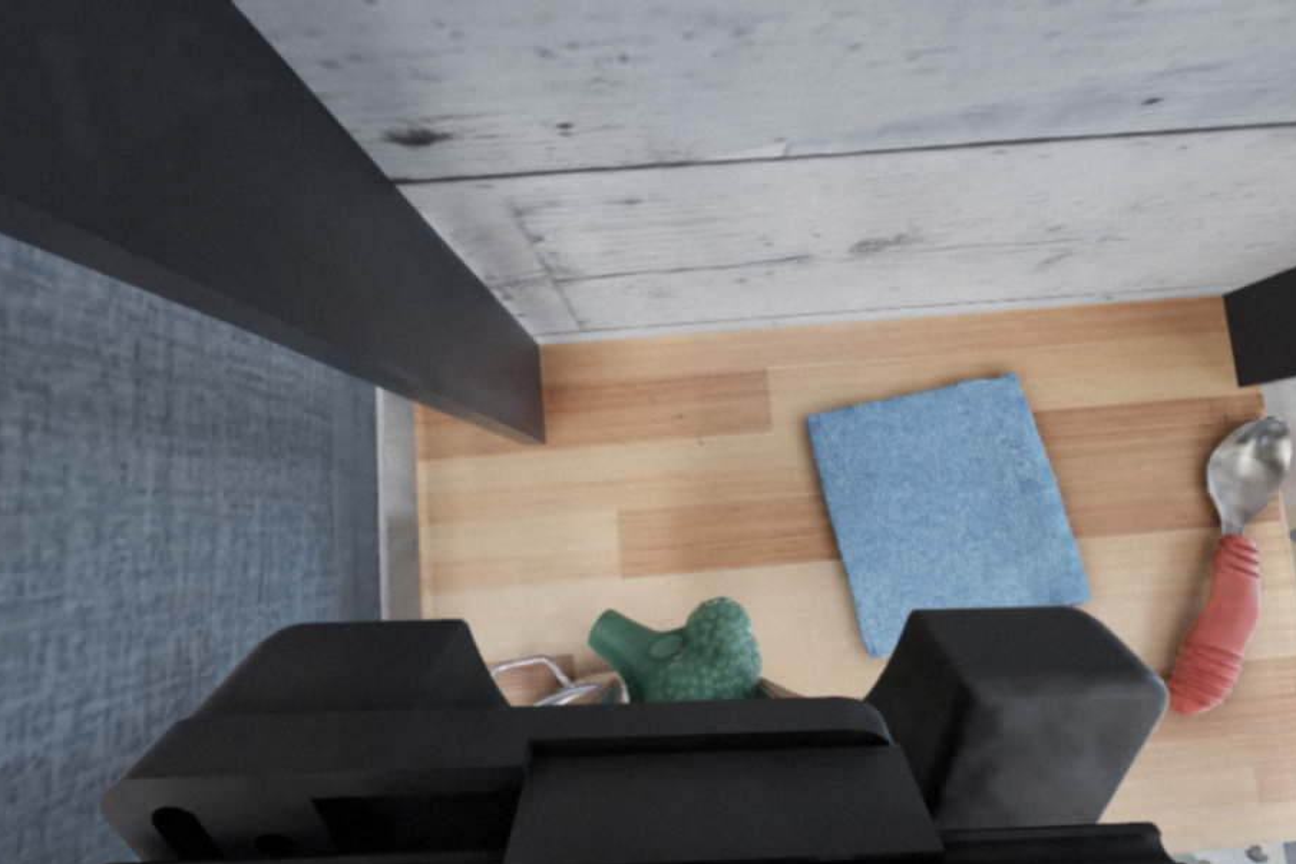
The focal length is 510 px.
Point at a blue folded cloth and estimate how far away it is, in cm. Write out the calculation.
Location: (898, 499)
Edge pixels: (835, 539), (1056, 480)
Size in the image = sqrt((1056 - 835)^2 + (539 - 480)^2) = 229 px
Real size: about 10.0 cm
Depth = focal length * real size / size in the image = 510 * 10.0 / 229 = 22.3 cm
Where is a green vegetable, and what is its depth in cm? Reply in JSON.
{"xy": [707, 671], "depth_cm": 13.2}
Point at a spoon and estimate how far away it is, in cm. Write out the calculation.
Location: (1200, 664)
Edge pixels: (1196, 713), (1257, 420)
Size in the image = sqrt((1257 - 1196)^2 + (713 - 420)^2) = 299 px
Real size: about 13.0 cm
Depth = focal length * real size / size in the image = 510 * 13.0 / 299 = 22.2 cm
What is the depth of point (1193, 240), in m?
0.177
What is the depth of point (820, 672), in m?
0.222
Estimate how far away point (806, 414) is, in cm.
23.2
